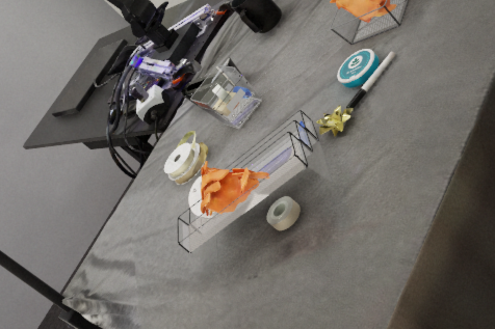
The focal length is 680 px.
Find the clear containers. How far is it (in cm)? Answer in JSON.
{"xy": [294, 141], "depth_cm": 107.0}
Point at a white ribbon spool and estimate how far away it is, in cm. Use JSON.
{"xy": [176, 161], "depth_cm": 150.2}
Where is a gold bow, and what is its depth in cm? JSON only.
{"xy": [333, 122], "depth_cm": 115.4}
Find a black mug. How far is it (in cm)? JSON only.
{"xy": [268, 12], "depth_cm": 162.5}
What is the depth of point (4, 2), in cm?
337.7
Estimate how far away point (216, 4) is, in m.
2.085
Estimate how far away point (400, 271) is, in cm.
86.6
